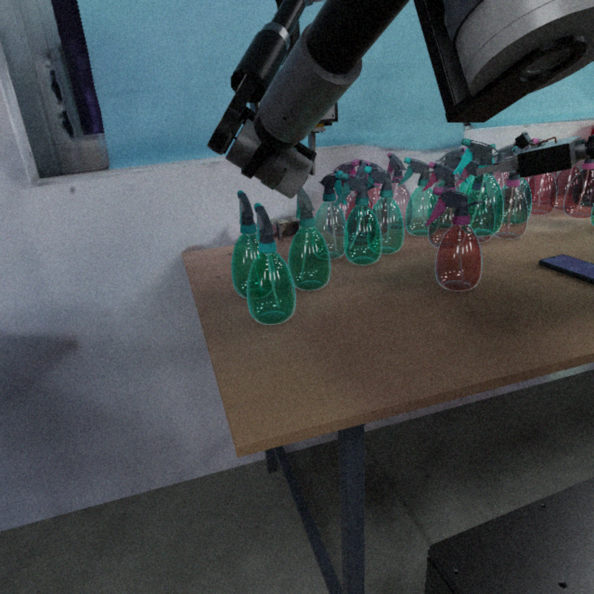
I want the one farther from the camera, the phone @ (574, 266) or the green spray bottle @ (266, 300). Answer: phone
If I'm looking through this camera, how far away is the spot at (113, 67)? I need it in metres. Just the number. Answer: 1.102
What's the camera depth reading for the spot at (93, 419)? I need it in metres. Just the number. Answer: 1.315
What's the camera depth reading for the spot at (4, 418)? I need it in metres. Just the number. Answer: 1.236
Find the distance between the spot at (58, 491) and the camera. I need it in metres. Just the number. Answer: 1.369
